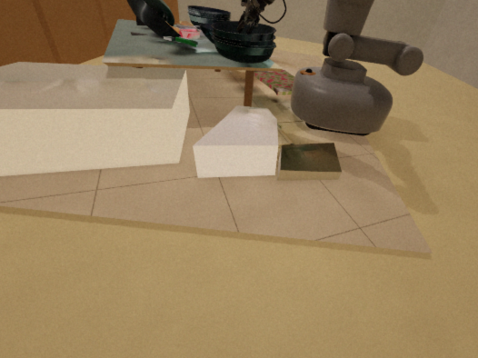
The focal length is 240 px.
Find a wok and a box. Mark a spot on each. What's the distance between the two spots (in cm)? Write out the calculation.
Wok: at (253, 56), depth ≈ 116.1 cm
Box: at (313, 164), depth ≈ 101.6 cm
Gap across the image ≈ 59.2 cm
Depth gap = 116.1 - 101.6 = 14.5 cm
Total distance = √(gap across the image² + depth gap²) = √(59.2² + 14.5²) = 60.9 cm
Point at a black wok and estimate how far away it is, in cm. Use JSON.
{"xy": [156, 20], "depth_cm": 130.8}
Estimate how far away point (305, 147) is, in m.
1.10
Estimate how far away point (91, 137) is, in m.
0.81
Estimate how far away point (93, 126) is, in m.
0.79
